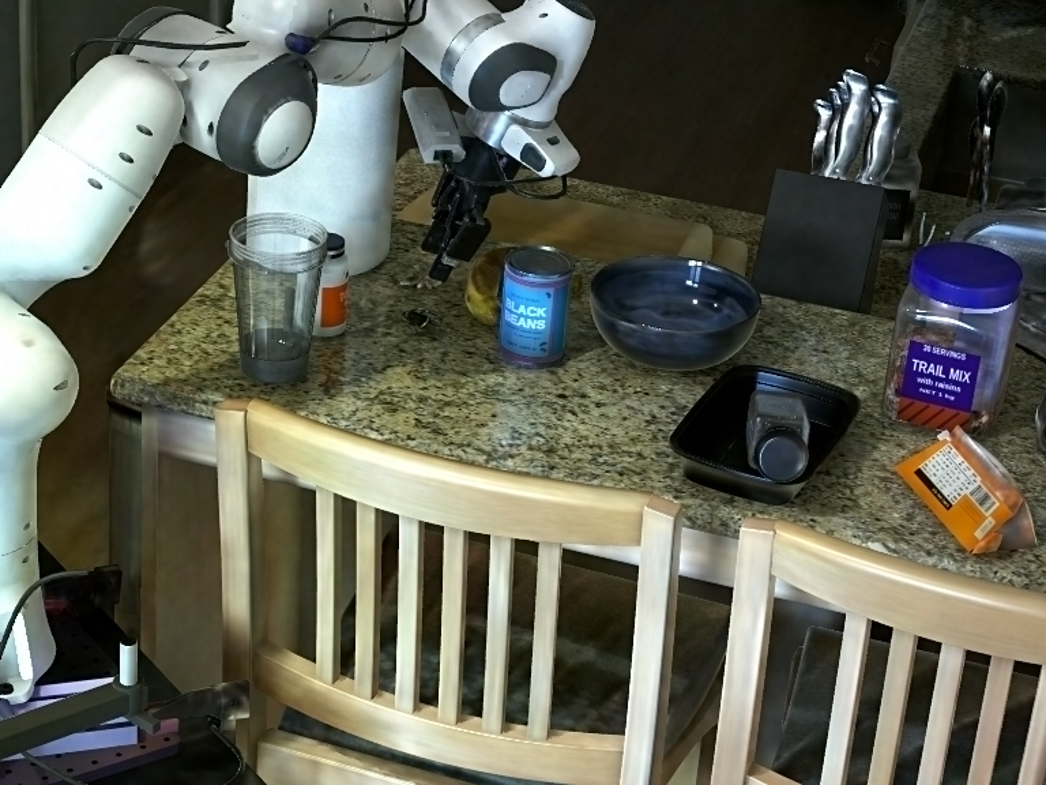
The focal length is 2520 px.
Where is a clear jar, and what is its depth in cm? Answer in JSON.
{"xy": [974, 355], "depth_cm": 258.1}
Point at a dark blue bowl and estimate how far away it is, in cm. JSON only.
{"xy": [710, 301], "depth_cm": 281.4}
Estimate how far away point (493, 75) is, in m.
2.596
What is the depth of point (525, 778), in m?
2.543
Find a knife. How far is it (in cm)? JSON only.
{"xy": [861, 111], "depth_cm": 297.2}
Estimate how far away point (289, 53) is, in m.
2.322
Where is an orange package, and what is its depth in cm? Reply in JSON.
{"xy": [988, 491], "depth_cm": 247.0}
